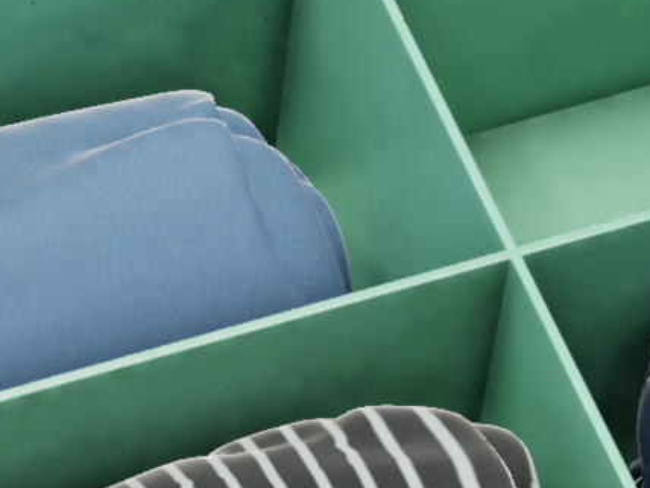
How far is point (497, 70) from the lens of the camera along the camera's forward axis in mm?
707

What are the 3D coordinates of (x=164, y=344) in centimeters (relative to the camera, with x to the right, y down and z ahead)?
(-1.8, 1.1, 63.9)

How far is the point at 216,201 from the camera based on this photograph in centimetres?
64.2

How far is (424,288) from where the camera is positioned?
0.624 m

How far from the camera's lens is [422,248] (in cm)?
65.5

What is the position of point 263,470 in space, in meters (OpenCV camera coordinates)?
(-0.007, 0.024, 0.606)

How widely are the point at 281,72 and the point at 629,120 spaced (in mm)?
54

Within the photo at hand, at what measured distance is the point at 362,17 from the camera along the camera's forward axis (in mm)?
653

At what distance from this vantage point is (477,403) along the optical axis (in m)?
0.649

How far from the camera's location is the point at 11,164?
64.5cm

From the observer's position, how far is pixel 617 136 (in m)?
0.719

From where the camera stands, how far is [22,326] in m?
0.633

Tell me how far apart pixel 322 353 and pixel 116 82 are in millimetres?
64

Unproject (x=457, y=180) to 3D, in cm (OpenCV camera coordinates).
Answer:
(1.5, -0.7, 63.6)
